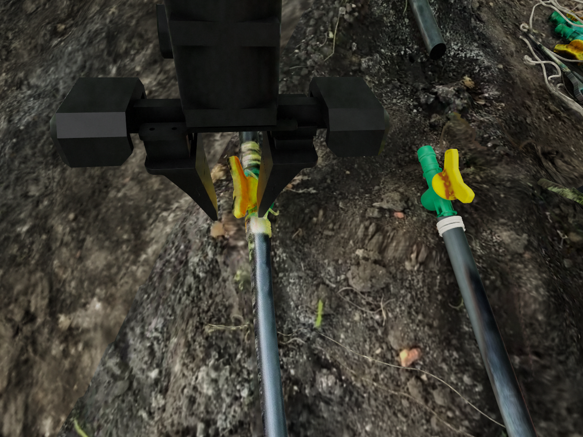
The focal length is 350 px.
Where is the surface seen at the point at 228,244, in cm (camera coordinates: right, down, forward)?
(-5.9, 2.5, 32.8)

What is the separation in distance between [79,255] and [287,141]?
357 mm

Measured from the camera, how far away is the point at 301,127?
8.51 inches

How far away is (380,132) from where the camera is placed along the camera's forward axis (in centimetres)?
20.3

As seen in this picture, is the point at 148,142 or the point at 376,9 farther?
the point at 376,9

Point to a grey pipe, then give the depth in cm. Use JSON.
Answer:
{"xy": [471, 277], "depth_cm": 27.9}

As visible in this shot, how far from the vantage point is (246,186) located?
0.940ft

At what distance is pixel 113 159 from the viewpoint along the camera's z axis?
0.188 metres

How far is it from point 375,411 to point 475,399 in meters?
0.084

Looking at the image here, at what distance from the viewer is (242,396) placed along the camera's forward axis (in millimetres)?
296

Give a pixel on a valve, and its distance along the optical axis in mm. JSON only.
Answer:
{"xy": [563, 28], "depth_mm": 570}

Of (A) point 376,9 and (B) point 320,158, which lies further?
(A) point 376,9

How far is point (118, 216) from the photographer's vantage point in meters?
0.420

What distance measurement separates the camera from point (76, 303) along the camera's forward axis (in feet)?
1.379

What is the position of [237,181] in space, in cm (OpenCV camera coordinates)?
(-4.3, -2.9, 27.5)

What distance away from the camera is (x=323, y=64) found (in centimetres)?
40.3

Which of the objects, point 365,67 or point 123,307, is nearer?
point 123,307

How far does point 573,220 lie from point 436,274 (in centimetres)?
18.1

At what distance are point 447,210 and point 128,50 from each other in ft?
1.672
